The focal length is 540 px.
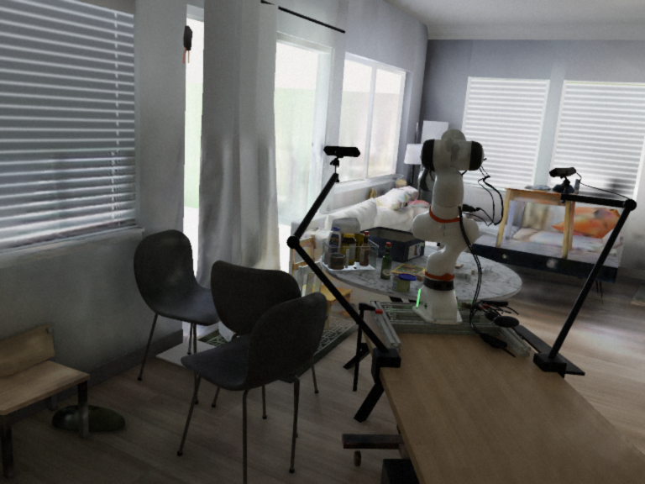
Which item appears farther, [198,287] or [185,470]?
[198,287]

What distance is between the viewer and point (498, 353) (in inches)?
74.97

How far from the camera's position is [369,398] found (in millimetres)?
2764

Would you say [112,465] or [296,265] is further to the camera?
[296,265]

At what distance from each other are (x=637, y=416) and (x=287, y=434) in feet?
6.39

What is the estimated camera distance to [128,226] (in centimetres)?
294.9

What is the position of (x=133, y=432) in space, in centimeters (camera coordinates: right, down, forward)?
(-87.8, 88.1, 249.8)

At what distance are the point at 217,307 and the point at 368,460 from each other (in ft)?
3.29

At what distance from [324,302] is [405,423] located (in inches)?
32.96

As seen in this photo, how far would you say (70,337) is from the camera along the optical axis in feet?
8.87

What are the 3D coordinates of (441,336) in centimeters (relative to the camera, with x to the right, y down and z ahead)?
(44.5, 35.4, 201.7)

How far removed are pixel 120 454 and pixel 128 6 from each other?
6.968 feet

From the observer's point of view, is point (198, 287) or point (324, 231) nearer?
point (198, 287)

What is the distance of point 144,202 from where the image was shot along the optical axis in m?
2.97

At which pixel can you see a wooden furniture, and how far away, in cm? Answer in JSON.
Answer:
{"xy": [39, 344], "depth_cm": 246.4}

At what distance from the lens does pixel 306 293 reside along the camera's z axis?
3.57 meters

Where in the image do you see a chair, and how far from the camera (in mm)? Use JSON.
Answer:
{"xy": [291, 333], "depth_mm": 2056}

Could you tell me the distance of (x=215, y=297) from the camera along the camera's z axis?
8.621 ft

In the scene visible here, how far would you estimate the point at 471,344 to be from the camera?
1.97 meters
